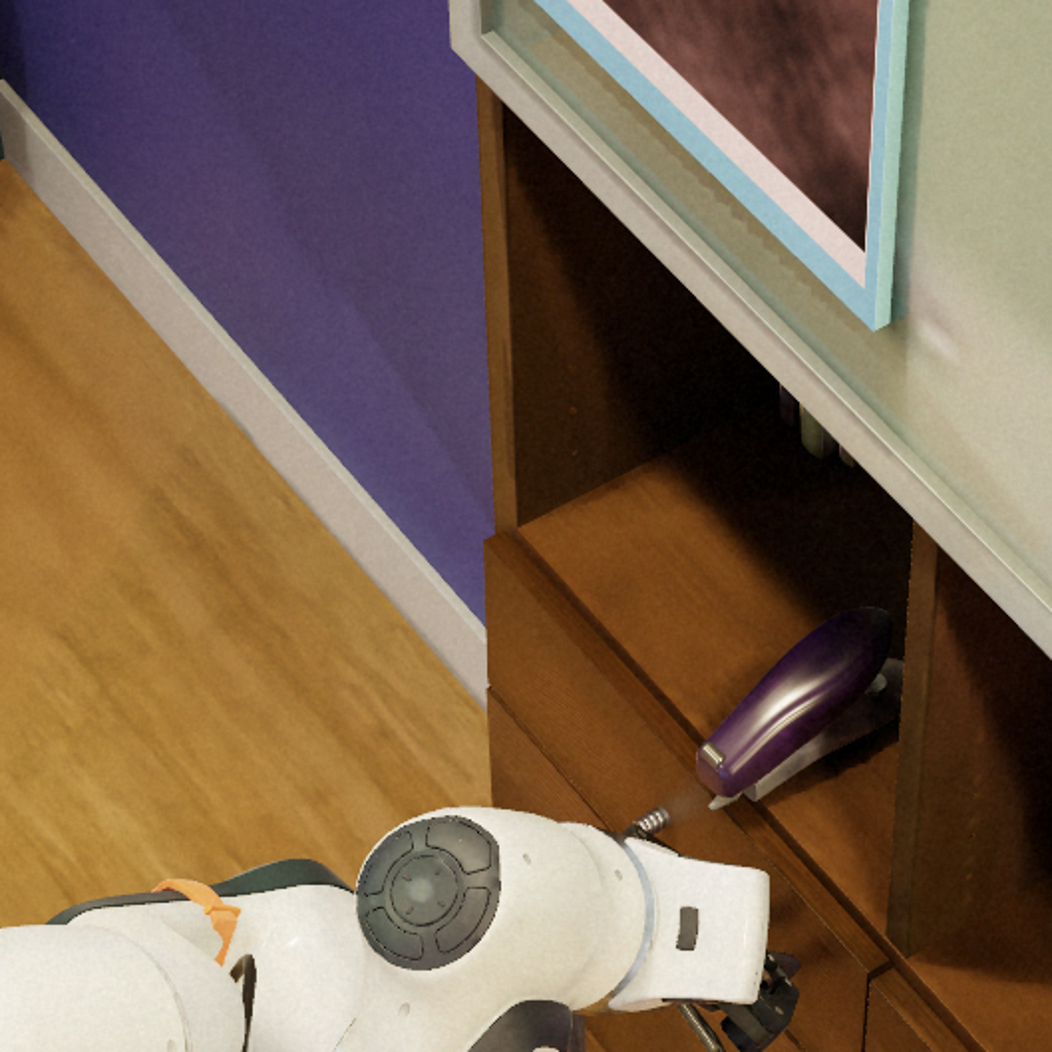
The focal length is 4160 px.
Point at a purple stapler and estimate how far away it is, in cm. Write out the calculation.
Pixel: (810, 718)
Edge pixels: (696, 767), (888, 652)
Size in pixels = √((888 - 696)² + (767 - 652)²) = 224 px
Actual size ≈ 11.4 cm
Distance = focal length × actual size / size in pixels = 4160 × 11.4 / 224 = 211.7 cm
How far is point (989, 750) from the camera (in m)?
1.962
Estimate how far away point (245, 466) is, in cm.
375.4
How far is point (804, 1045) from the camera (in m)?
2.169
